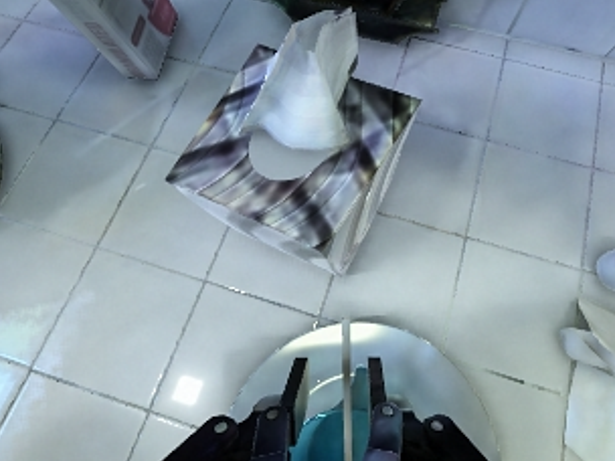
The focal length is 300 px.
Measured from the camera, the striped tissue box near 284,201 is 16.4 cm away.
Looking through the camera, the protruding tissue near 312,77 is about 13.2 cm away.
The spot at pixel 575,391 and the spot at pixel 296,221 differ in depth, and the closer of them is the spot at pixel 296,221.
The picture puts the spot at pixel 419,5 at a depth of 30.4 cm.
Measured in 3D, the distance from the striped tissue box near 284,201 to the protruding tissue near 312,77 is 6.2 cm.
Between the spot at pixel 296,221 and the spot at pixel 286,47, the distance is 7.8 cm.
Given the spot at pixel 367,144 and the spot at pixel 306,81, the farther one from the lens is the spot at pixel 367,144.
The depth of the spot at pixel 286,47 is 12.0 cm.
